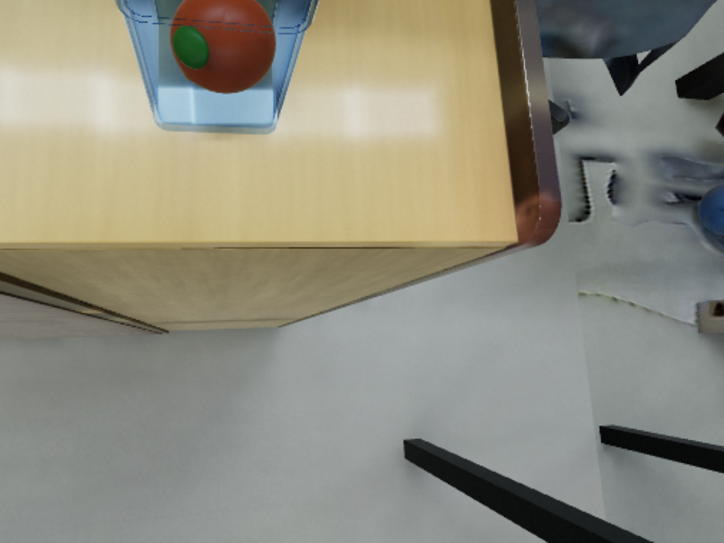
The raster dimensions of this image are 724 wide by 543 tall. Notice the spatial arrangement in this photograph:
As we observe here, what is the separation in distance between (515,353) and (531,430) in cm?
20.4

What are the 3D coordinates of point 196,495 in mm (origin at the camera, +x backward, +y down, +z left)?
(-1091, 512, 382)

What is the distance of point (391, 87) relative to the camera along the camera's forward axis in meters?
0.24

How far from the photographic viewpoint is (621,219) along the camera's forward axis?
1.55m

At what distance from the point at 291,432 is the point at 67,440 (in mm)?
504

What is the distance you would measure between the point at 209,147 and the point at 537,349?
1.34m

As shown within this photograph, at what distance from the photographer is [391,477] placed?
4.035 ft

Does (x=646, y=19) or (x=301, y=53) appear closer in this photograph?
(x=301, y=53)

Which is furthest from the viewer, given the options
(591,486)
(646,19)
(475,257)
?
(591,486)

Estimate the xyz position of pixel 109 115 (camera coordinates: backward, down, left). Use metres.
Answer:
(-0.200, -0.069, 0.111)

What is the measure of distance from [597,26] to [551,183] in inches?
31.72

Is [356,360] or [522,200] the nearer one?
[522,200]

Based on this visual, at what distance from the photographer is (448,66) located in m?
0.25

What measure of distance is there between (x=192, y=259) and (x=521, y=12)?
0.20 meters

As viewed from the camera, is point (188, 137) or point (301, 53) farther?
point (301, 53)

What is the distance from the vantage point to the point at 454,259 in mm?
286

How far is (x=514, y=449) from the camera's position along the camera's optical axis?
1338 millimetres

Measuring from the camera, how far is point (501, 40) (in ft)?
0.85

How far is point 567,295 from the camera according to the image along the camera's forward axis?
4.784 ft

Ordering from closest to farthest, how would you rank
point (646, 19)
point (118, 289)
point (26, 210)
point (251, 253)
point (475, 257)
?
point (26, 210), point (251, 253), point (475, 257), point (118, 289), point (646, 19)

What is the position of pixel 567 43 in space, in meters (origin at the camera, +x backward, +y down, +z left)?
(-0.890, -0.402, -0.354)

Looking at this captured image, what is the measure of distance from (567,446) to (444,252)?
131.8 centimetres

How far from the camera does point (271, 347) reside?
1.19 meters
